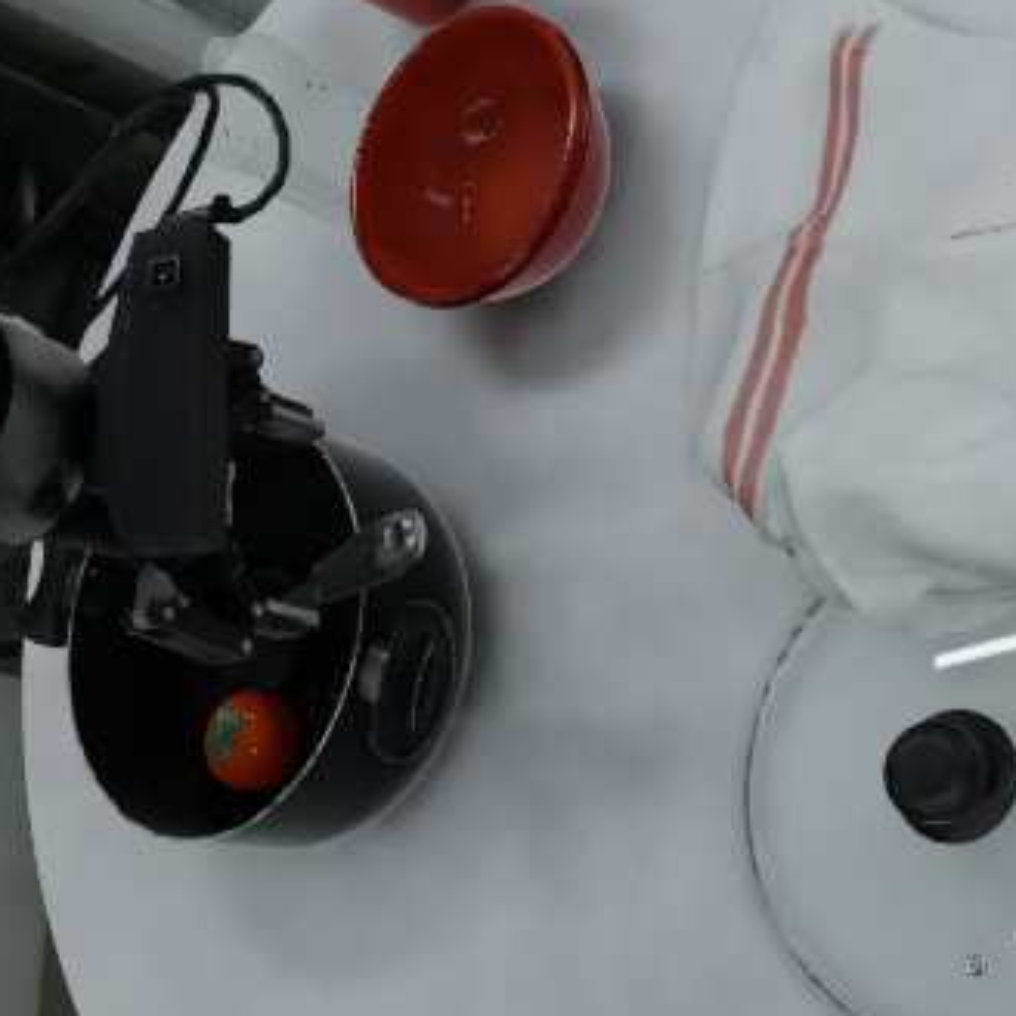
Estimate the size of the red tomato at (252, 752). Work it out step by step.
True size ≈ 5.8 cm
Edge pixels: (252, 691), (252, 789)
Size in the image = 789 − 691 = 98 px
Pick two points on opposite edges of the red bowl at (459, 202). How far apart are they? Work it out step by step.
True size ≈ 16.2 cm
Edge pixels: (396, 295), (536, 16)
Size in the image = √((536 − 396)² + (295 − 16)²) = 312 px
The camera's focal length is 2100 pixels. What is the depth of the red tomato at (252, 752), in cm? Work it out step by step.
Distance = focal length × true size / size in the image = 2100 × 5.8 / 98 = 124.3 cm
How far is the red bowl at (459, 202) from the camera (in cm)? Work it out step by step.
Distance = focal length × true size / size in the image = 2100 × 16.2 / 312 = 109.0 cm
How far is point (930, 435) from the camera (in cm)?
92.0
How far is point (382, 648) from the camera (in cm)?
108.1
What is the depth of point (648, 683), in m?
1.084
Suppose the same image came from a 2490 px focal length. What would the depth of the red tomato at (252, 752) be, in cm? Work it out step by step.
Distance = focal length × true size / size in the image = 2490 × 5.8 / 98 = 147.4 cm
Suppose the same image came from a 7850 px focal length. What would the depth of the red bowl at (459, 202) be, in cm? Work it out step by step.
Distance = focal length × true size / size in the image = 7850 × 16.2 / 312 = 407.6 cm
